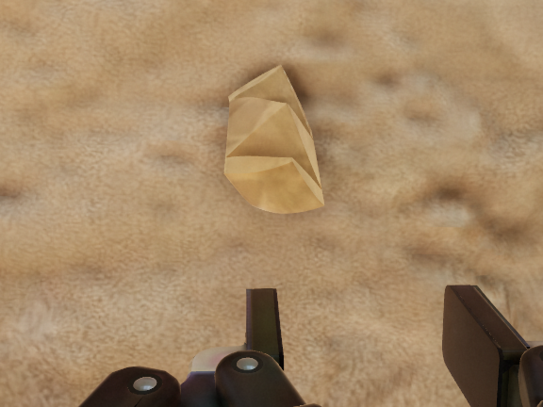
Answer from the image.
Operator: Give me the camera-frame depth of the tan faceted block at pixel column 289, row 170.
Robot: 7.6 inches.
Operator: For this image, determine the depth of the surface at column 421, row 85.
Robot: 10.0 inches.
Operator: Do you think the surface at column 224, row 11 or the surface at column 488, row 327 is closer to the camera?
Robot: The surface at column 488, row 327.
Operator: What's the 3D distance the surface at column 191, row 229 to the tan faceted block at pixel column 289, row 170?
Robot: 2.8 inches.
